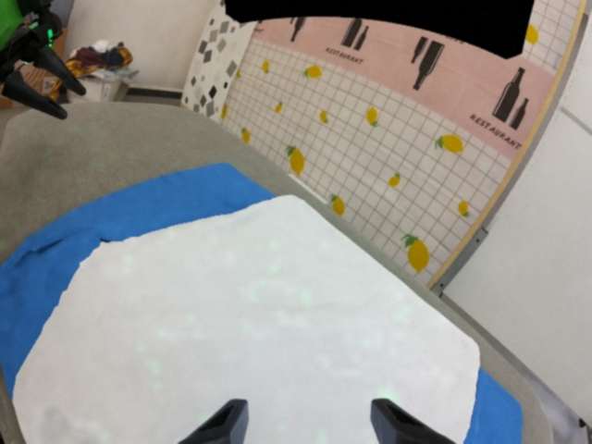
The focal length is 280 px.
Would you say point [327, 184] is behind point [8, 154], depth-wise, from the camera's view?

Yes

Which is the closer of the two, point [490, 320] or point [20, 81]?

point [20, 81]

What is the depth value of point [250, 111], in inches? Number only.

48.5

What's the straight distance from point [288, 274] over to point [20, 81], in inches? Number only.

12.7

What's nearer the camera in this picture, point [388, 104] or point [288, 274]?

point [288, 274]

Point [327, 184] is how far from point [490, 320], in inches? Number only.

31.9

